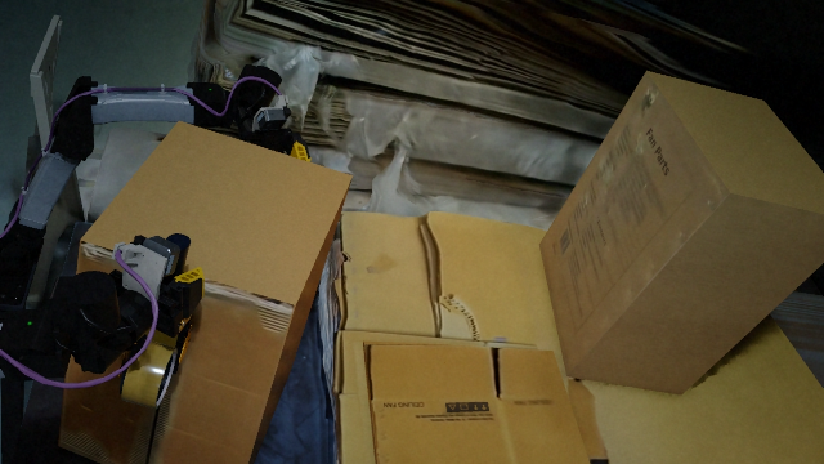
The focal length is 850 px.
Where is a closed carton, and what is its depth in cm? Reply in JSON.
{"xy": [742, 203], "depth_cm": 139.1}
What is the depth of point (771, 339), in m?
2.007
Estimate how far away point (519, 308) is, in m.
1.835
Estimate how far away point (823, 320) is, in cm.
219.1
